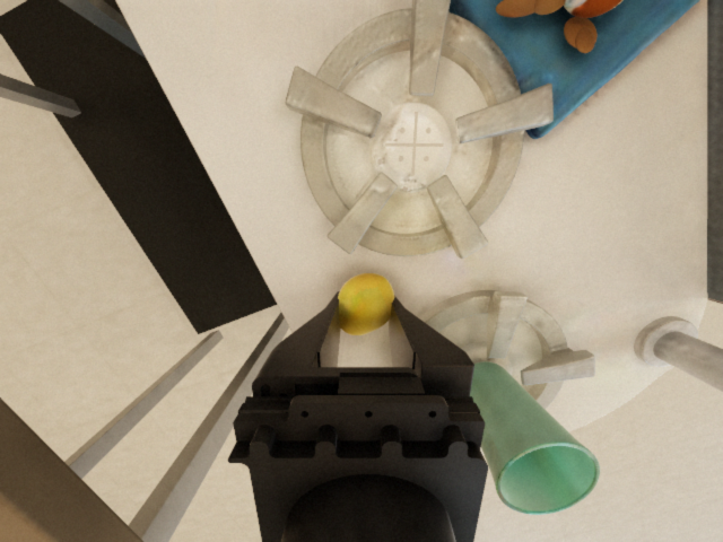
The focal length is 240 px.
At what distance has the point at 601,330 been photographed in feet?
0.611

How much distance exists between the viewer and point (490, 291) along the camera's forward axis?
17.3 cm

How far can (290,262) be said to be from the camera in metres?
0.170

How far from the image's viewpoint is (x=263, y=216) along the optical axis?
16.1 centimetres

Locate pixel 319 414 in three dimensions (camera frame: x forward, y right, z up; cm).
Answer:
(7.6, -1.3, -4.5)

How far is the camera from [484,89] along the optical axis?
139mm

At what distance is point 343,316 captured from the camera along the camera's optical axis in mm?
148

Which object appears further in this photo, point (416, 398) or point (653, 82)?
point (653, 82)

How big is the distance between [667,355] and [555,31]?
22.8 centimetres

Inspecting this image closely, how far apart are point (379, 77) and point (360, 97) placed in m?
0.015

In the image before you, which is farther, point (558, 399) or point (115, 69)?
point (115, 69)

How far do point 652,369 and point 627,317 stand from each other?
5.8 cm

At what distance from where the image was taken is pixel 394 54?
5.36 inches

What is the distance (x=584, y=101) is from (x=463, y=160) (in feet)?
0.232

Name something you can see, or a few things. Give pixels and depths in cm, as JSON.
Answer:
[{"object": "green cup", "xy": [525, 430], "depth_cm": 11.9}]

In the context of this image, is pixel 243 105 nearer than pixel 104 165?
Yes

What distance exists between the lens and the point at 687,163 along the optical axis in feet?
0.504

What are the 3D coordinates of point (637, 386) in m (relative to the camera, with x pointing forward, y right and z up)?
(0.201, 0.230, -0.096)
